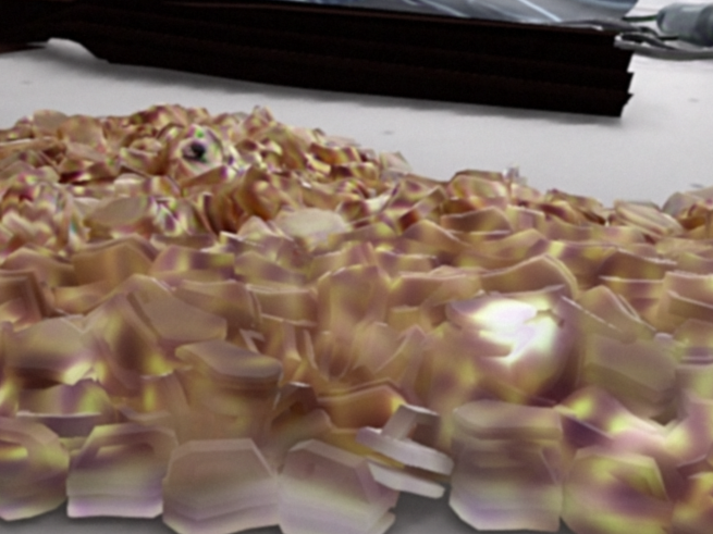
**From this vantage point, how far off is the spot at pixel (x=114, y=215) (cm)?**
15.1

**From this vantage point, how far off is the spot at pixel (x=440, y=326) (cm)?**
12.5

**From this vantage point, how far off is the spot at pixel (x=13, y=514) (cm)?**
10.3

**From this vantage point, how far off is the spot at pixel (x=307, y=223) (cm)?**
15.7

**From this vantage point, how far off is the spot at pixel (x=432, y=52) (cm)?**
36.3

